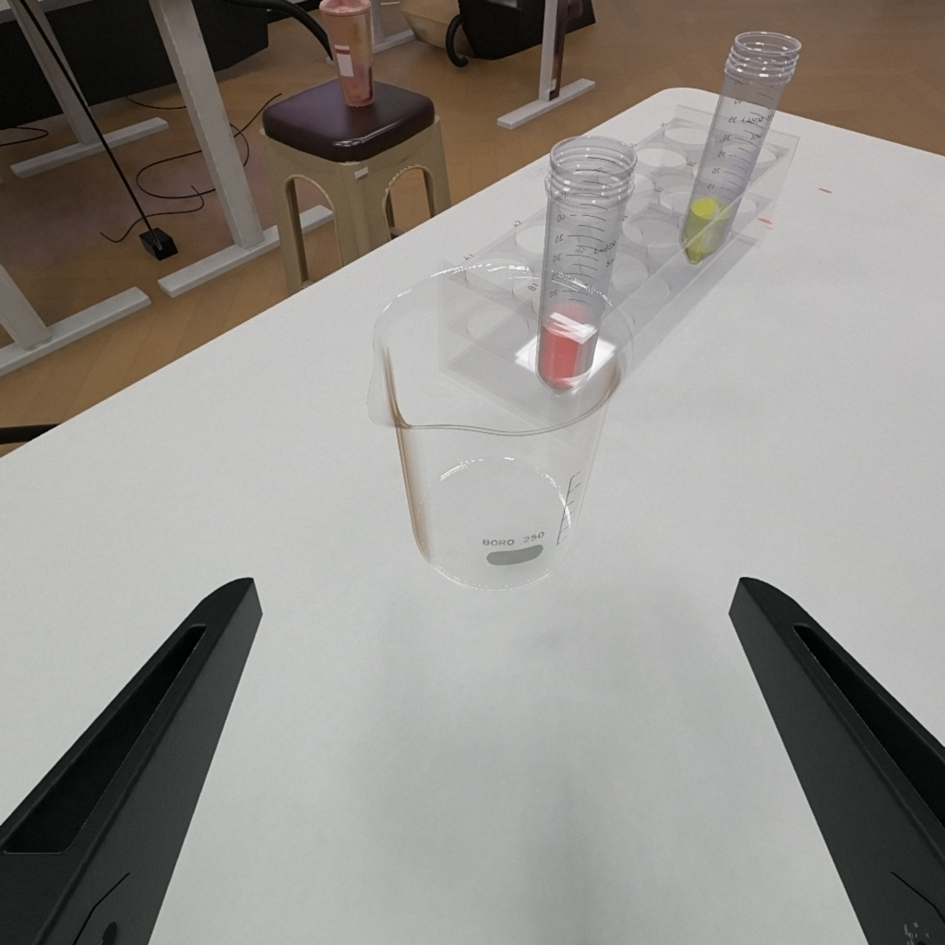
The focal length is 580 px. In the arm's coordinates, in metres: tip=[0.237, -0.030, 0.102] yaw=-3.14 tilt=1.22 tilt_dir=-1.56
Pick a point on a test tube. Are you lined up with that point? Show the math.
Test tube: pixel (757, 90)
Where the gripper would land if lowered straight down: (488, 733)
Error right in the picture ≈ 0.128 m
Error up in the picture ≈ 0.257 m
Picture right, in the arm's axes = (cos(yaw), sin(yaw)) = (cos(-3.14), sin(-3.14)) = (-1.000, -0.002)
Picture up, in the arm's axes = (-sin(yaw), cos(yaw)) = (0.002, -1.000)
Move = error right × picture right + error up × picture up = 0.128 × (-1.000, -0.002) + 0.257 × (0.002, -1.000) = (-0.127, -0.257) m
Goal = tip + move = (0.237, -0.030) + (-0.127, -0.257) = (0.110, -0.287) m
Distance to move = √((-0.127)² + (-0.257)²) = 0.287 m
Lined up (within 0.02 m)? 0.287 ≥ 0.02, so no
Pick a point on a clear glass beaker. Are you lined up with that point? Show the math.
Clear glass beaker: pixel (520, 396)
Where the gripper would land if lowered straight down: (488, 733)
Error right in the picture ≈ 0.014 m
Error up in the picture ≈ 0.117 m
Picture right, in the arm's axes = (cos(yaw), sin(yaw)) = (cos(-3.14), sin(-3.14)) = (-1.000, -0.002)
Picture up, in the arm's axes = (-sin(yaw), cos(yaw)) = (0.002, -1.000)
Move = error right × picture right + error up × picture up = 0.014 × (-1.000, -0.002) + 0.117 × (0.002, -1.000) = (-0.014, -0.117) m
Goal = tip + move = (0.237, -0.030) + (-0.014, -0.117) = (0.223, -0.147) m
Distance to move = √((-0.014)² + (-0.117)²) = 0.118 m
Lined up (within 0.02 m)? 0.118 ≥ 0.02, so no
